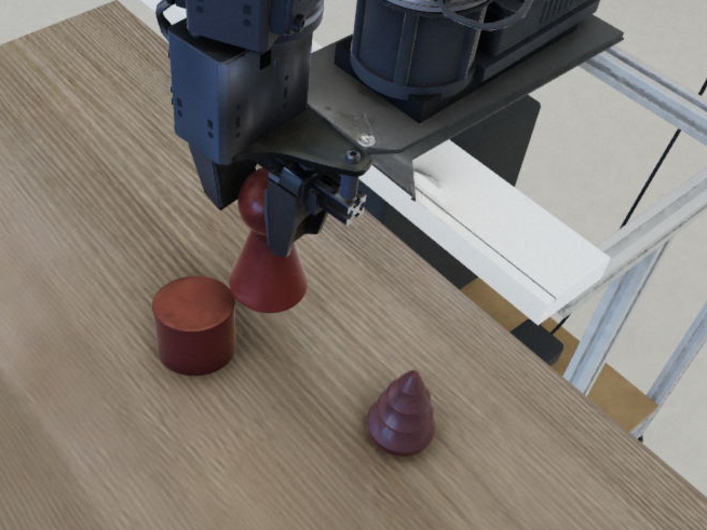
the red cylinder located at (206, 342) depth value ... 0.437 m
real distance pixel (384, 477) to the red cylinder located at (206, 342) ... 0.110 m
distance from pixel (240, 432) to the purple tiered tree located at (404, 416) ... 0.084 m
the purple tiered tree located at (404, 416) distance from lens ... 0.422 m
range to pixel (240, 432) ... 0.439 m
